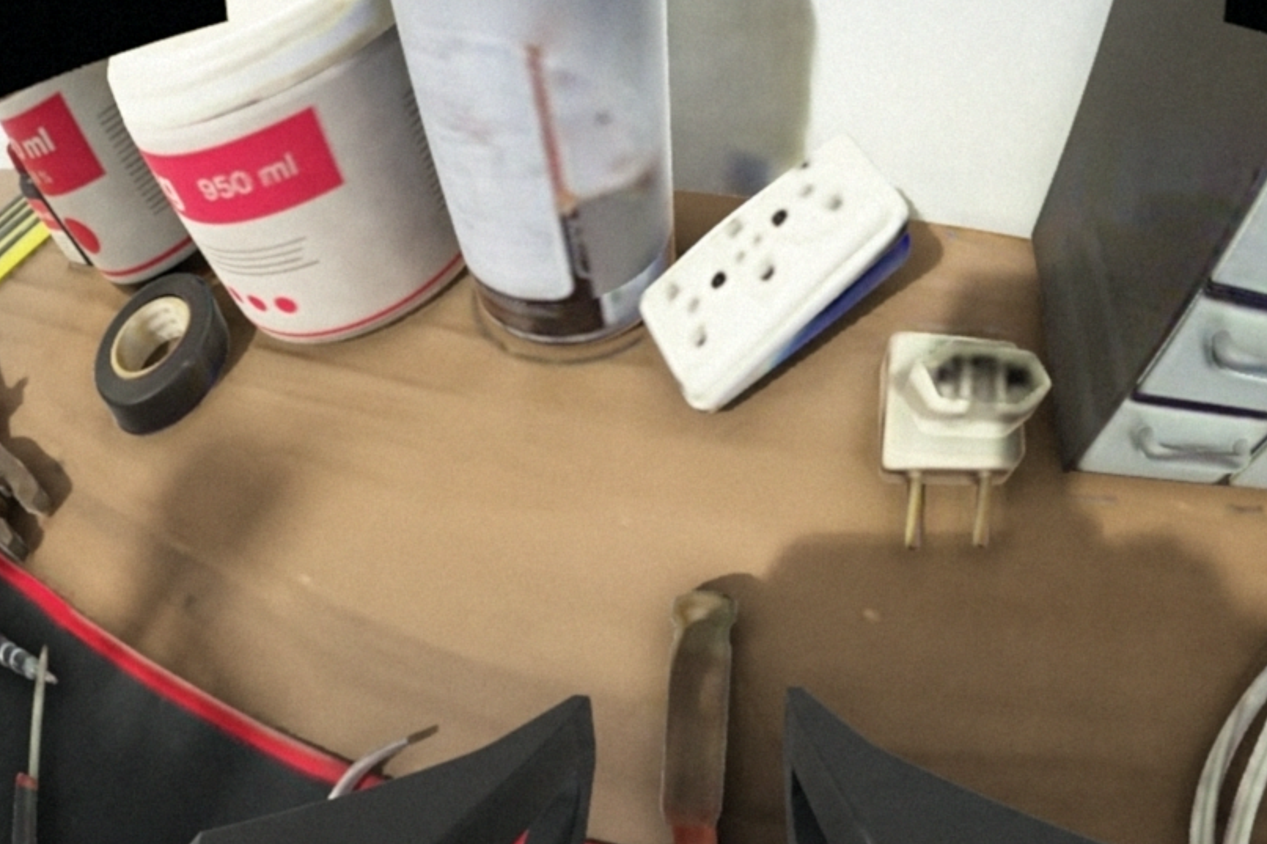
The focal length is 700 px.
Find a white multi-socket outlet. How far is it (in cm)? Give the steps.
Pixel: (714, 346)
Edges: (663, 359), (891, 184)
Span in the image = sqrt((891 - 663)**2 + (359 - 184)**2) = 287 px
Actual span ~ 7.4 cm
Distance from the camera = focal length * actual span / span in the image = 700 * 7.4 / 287 = 18.0 cm
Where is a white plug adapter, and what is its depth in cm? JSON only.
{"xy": [970, 384], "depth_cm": 15.5}
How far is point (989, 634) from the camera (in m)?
0.148
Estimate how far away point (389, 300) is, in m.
0.201
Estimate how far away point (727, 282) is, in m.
0.182
